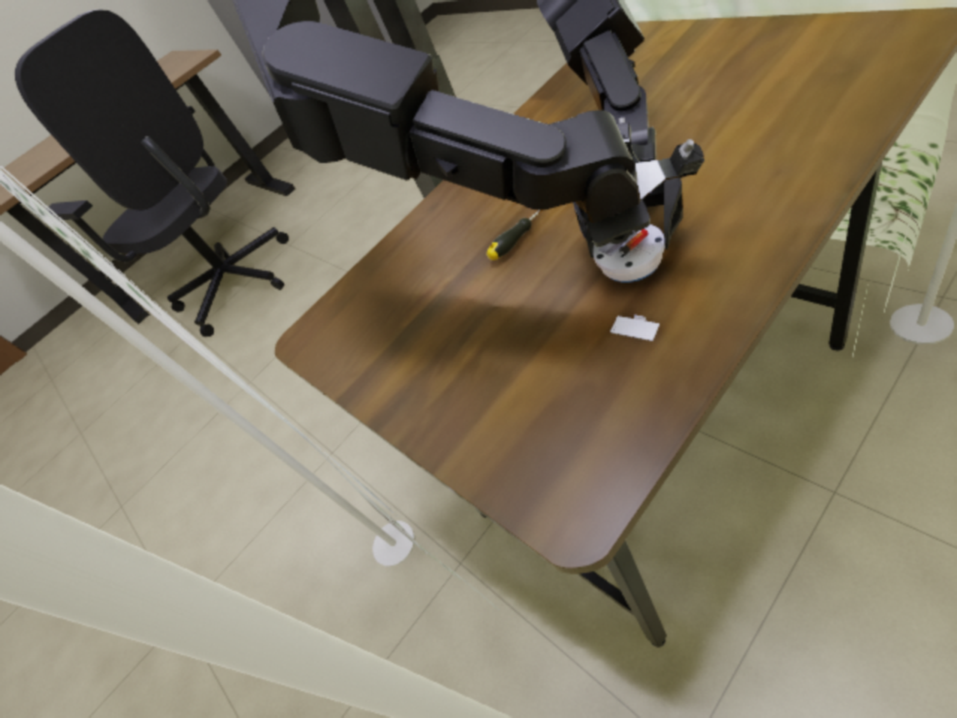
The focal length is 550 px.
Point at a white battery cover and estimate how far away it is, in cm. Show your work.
Position in the image: (627, 325)
Edges: (614, 322), (656, 330)
Apparent size = √((656 - 614)² + (330 - 322)²) = 43 px
Real size ≈ 5.1 cm
Depth = focal length × real size / apparent size = 550 × 5.1 / 43 = 65.2 cm
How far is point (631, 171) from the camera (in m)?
0.545
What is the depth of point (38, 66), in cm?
163.5
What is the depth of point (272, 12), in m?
0.599
